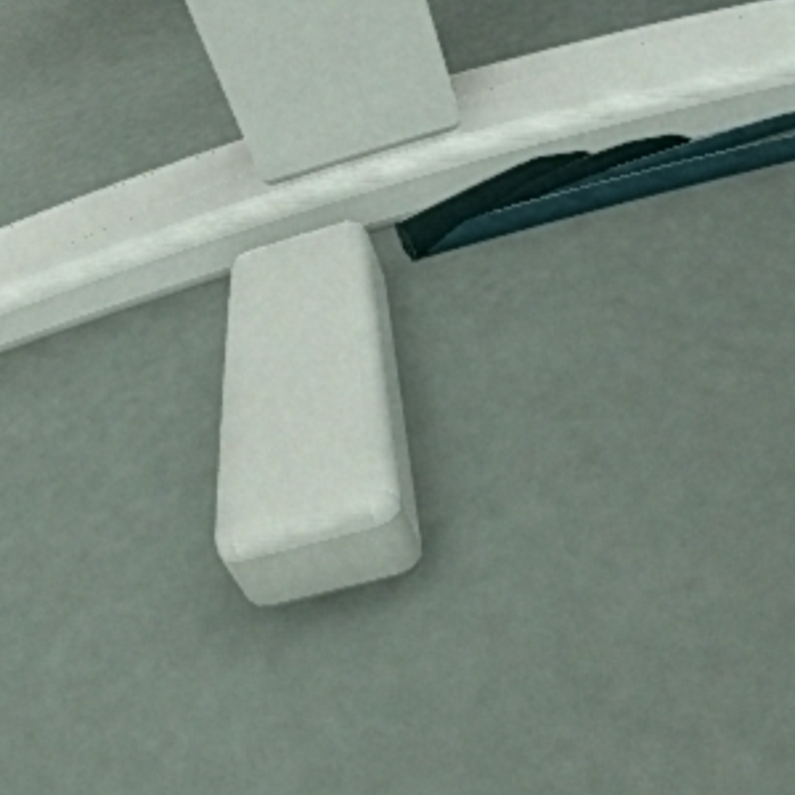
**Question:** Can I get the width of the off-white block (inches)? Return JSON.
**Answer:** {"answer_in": 2.1}

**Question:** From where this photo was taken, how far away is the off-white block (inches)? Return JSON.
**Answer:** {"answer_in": 11.1}

